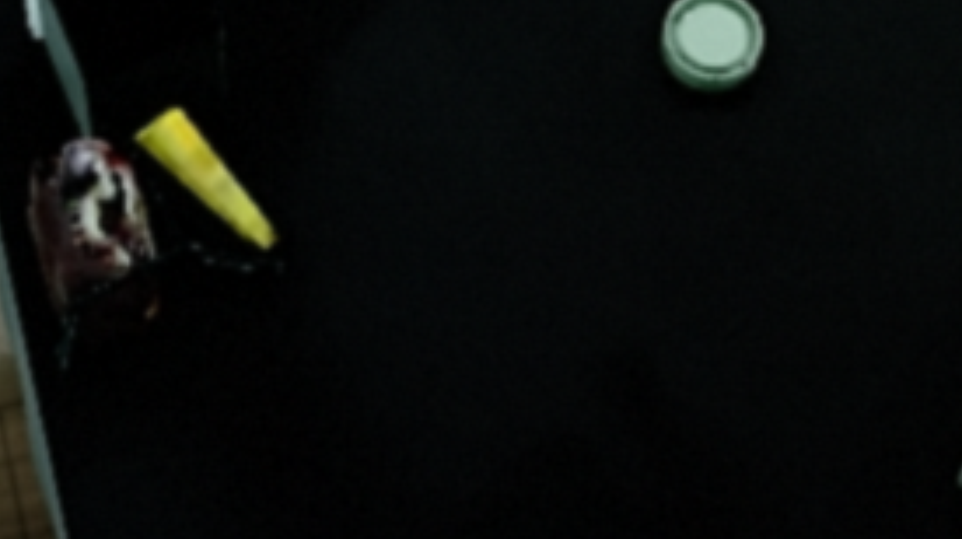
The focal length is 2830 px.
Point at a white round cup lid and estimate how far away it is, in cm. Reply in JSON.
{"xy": [729, 43], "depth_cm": 174.2}
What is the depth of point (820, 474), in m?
1.66
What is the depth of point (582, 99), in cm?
173.9
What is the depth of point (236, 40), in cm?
173.5
